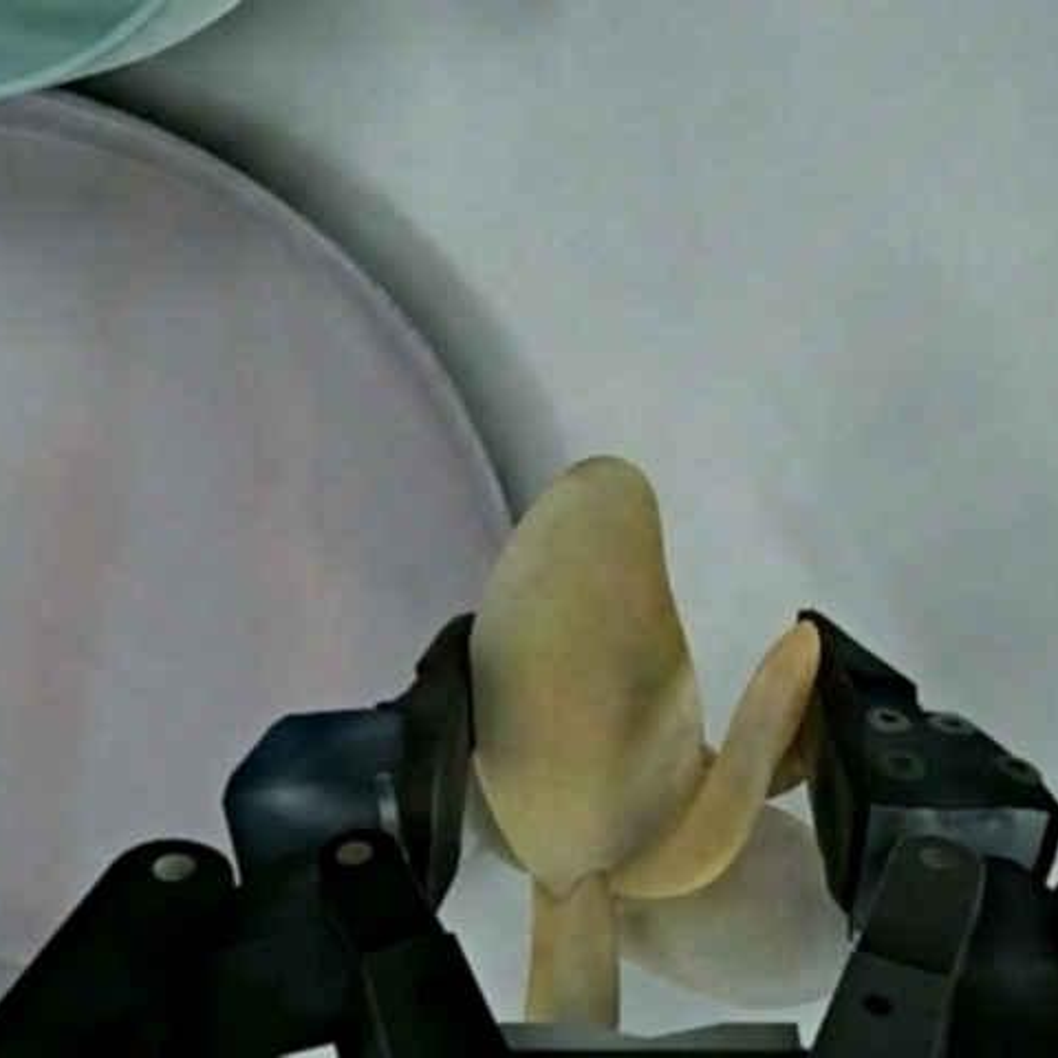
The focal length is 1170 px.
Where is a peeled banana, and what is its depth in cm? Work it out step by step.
Pixel: (616, 821)
Opposite edges: (610, 456), (670, 983)
Size in the image = √((670 − 610)² + (983 − 456)²) = 530 px
Real size ≈ 9.3 cm
Distance from the camera = focal length × real size ÷ size in the image = 1170 × 9.3 ÷ 530 = 20.5 cm
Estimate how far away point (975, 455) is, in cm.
29.3
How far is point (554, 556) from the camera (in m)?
0.190
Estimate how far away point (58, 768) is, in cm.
32.8
